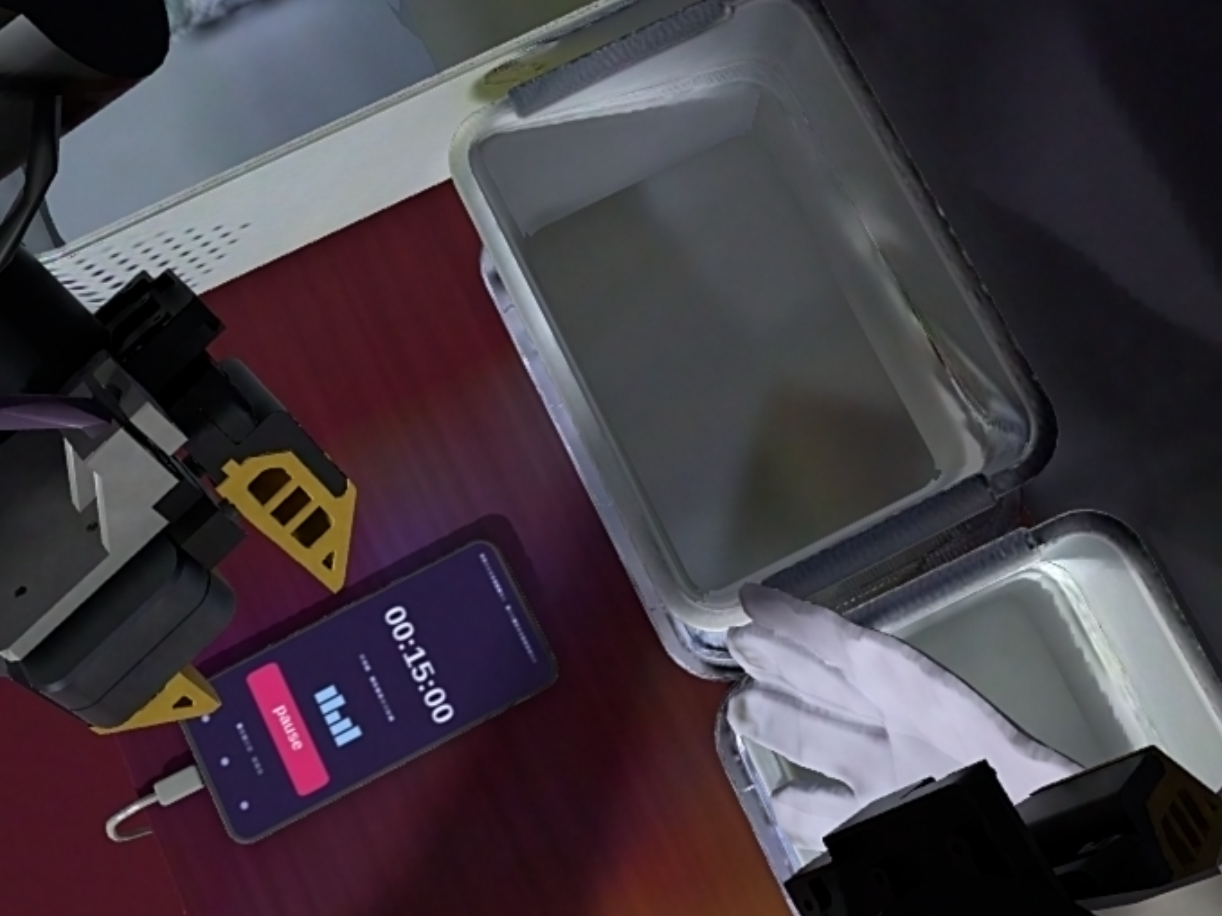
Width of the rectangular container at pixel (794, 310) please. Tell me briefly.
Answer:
For the rectangular container at pixel (794, 310), the width is 168 mm.
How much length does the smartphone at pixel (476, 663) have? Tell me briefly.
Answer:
From one end to the other, the smartphone at pixel (476, 663) is roughly 161 mm.
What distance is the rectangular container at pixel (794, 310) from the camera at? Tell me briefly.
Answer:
The rectangular container at pixel (794, 310) sits 768 mm from the camera.
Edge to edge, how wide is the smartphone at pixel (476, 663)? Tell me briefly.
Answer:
From the image, the width of the smartphone at pixel (476, 663) is estimated at 74 mm.
